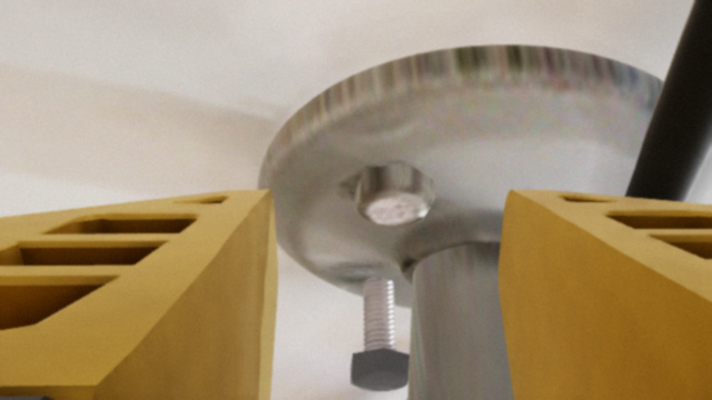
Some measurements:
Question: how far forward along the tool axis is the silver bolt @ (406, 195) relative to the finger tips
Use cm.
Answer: 0.9 cm

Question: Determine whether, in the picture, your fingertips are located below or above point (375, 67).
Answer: below

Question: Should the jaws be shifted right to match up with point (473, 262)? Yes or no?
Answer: yes

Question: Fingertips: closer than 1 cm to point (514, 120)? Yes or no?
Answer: no

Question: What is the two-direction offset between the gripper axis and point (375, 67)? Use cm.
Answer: 0.2 cm left / 1.5 cm up

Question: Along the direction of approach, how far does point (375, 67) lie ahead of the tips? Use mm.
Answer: 16 mm

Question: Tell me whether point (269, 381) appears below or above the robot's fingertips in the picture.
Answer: below

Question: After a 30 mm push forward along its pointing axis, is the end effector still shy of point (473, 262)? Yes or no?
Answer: no

